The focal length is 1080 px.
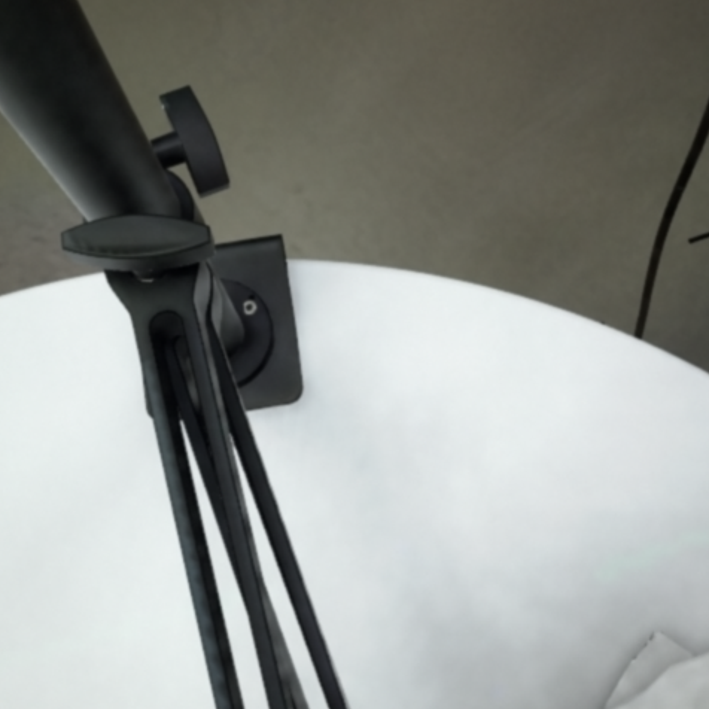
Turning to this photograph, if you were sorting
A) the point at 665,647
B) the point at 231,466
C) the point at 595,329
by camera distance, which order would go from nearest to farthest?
the point at 231,466 → the point at 665,647 → the point at 595,329

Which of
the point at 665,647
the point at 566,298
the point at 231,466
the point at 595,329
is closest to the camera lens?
the point at 231,466

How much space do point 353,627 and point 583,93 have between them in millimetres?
956

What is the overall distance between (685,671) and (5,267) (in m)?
1.02

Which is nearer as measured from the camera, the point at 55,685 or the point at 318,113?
the point at 55,685

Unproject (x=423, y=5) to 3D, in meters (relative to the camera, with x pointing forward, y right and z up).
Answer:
(1.332, 0.085, 0.427)

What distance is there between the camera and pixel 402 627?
0.51m

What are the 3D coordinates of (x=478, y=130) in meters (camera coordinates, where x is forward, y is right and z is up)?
(1.301, 0.149, 0.268)

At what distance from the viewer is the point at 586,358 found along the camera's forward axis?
20.88 inches

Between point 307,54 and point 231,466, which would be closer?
point 231,466

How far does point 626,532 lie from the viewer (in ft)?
1.69

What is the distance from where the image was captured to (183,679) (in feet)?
1.65

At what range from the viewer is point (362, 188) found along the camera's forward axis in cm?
129.0

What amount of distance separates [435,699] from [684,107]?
989 millimetres

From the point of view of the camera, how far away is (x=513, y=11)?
4.358 ft

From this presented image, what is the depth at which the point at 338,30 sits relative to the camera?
52.26 inches

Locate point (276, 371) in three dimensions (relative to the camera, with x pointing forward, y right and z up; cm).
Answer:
(52.5, -3.8, -0.8)

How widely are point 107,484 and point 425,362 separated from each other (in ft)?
0.55

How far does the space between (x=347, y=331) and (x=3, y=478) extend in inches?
7.22

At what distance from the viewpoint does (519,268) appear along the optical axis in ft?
4.16

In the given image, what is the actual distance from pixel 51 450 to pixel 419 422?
18.1 cm

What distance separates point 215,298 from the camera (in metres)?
0.32

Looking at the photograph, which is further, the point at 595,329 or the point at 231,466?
the point at 595,329
